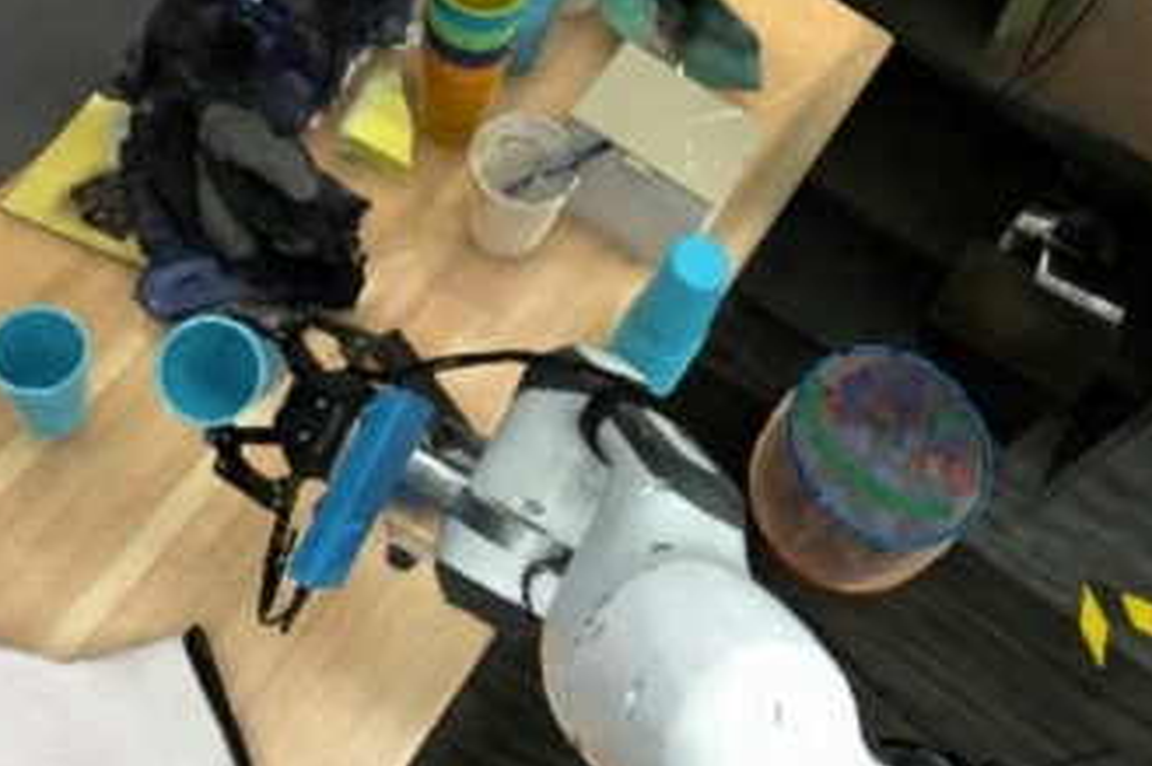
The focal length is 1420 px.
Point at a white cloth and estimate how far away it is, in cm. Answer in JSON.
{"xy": [103, 760], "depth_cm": 106.1}
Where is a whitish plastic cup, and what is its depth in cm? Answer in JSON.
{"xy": [526, 159], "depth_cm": 138.2}
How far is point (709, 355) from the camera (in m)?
2.604
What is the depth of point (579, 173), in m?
1.319
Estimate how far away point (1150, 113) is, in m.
1.984
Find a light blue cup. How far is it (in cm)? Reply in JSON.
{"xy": [190, 379], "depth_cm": 102.3}
